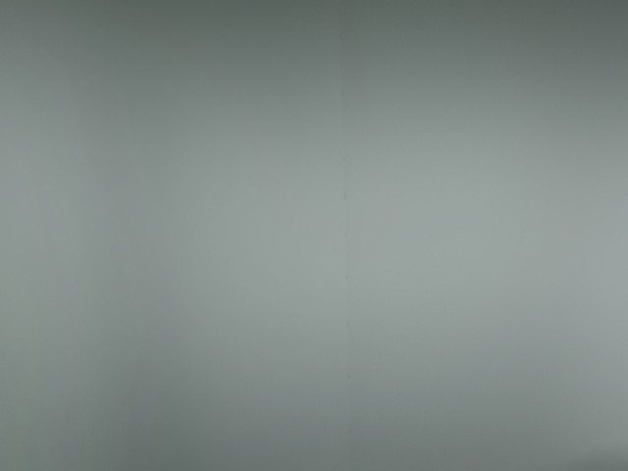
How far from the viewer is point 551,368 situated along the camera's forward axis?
6.9 cm

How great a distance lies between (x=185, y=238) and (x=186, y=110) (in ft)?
0.040

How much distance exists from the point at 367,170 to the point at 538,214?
0.054 feet

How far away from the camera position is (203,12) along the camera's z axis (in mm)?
64

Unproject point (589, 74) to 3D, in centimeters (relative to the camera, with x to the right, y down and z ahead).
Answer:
(2.5, -1.5, 6.4)

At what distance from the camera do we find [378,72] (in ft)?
0.214

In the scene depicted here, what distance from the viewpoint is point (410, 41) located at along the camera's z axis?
0.212ft

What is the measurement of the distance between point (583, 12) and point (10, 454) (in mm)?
69

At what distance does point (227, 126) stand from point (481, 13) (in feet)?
0.083

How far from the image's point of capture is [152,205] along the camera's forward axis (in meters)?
0.067

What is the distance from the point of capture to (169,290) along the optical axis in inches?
2.70

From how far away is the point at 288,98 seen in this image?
0.066 metres

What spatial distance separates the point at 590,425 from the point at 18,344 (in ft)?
0.184

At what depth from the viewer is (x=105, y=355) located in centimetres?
6.9

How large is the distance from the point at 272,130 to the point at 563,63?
2.7cm

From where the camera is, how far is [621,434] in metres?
0.069

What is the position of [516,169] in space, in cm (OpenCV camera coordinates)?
(1.9, -0.6, 6.6)

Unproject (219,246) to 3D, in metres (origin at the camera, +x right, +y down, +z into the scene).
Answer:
(-0.009, 0.001, 0.068)
